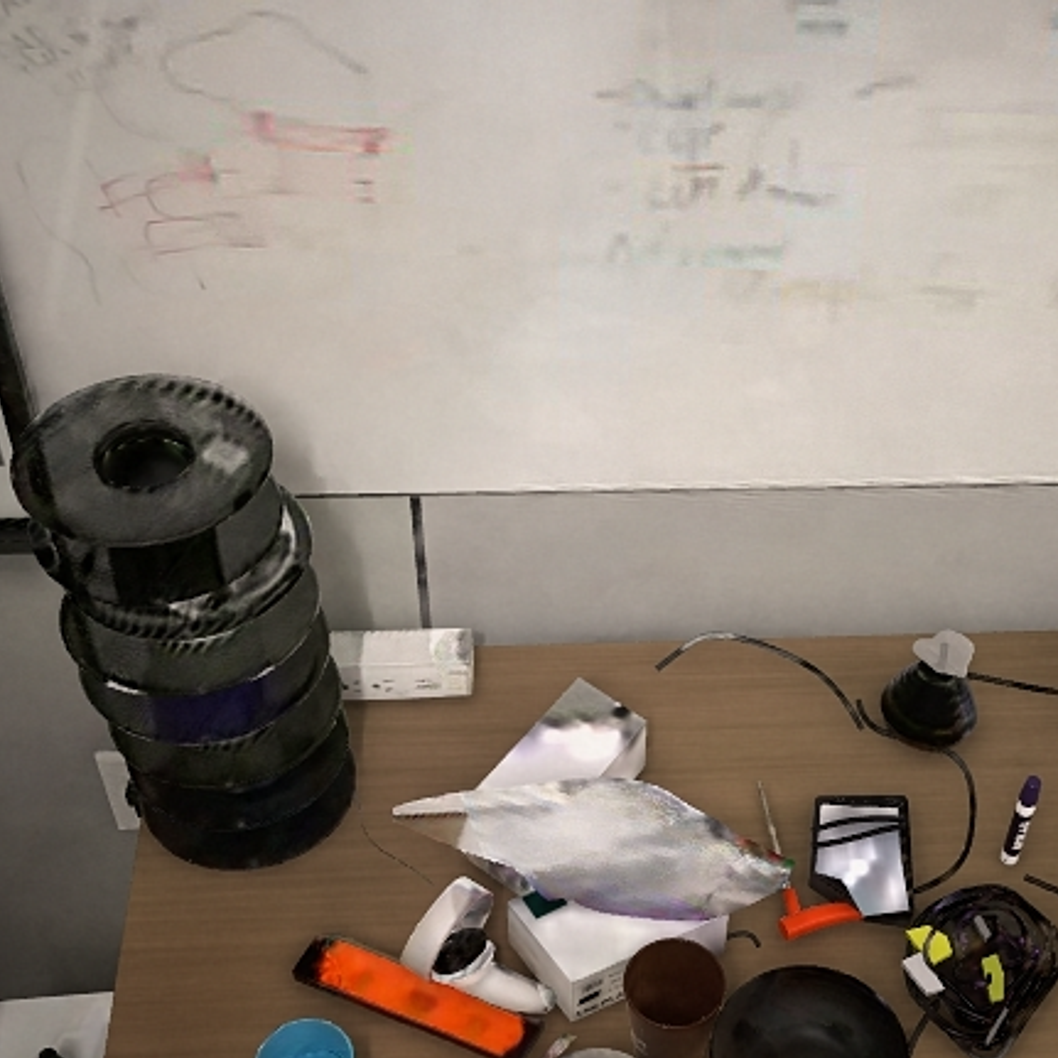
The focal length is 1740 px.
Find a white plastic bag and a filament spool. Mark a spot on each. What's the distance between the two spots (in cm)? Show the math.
White plastic bag: at (641, 877), depth: about 153.4 cm
Filament spool: at (320, 811), depth: about 164.3 cm
Gap in the image plane: about 31.5 cm
Depth gap = 164.3 - 153.4 = 10.9 cm
Distance = sqrt(gap in the image plane^2 + depth gap^2) = sqrt(31.5^2 + 10.9^2) = 33.3 cm
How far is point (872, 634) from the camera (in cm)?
190.4
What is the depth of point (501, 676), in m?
1.778
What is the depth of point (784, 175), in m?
1.456
